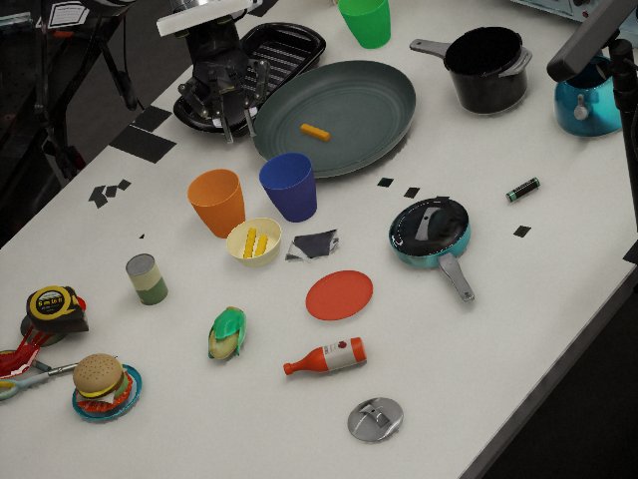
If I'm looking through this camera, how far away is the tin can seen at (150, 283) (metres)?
3.13 m
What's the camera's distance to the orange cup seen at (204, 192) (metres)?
3.23 m
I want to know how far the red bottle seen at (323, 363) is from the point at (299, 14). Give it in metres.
0.81 m
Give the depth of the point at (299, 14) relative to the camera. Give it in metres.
3.57 m
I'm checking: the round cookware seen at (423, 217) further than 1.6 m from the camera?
yes
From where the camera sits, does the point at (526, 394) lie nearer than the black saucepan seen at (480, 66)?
yes
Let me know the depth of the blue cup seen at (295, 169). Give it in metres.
3.21 m
